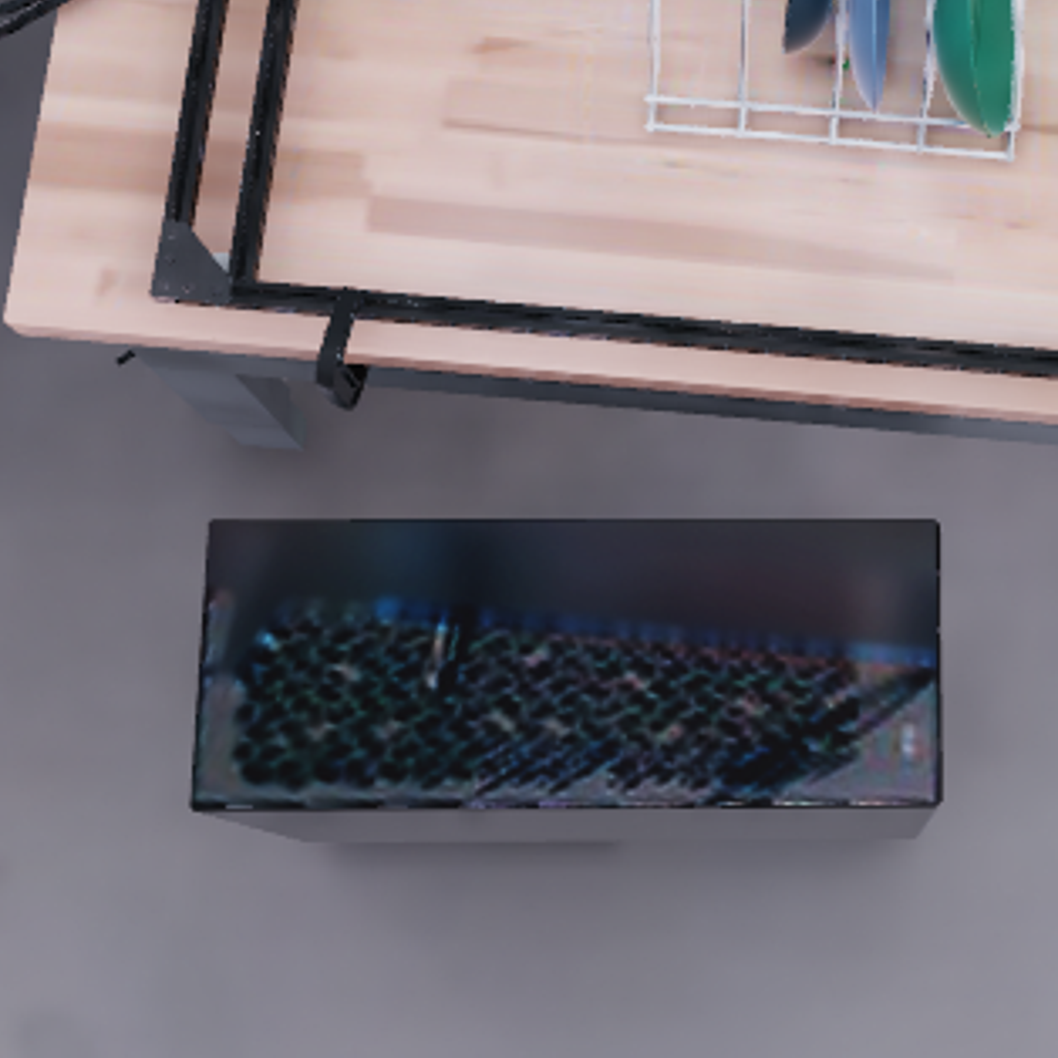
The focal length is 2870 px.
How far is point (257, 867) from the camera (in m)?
2.839
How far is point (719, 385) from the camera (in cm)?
219.2
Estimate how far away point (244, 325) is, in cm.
218.9
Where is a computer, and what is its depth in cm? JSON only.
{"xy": [567, 675], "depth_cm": 235.4}
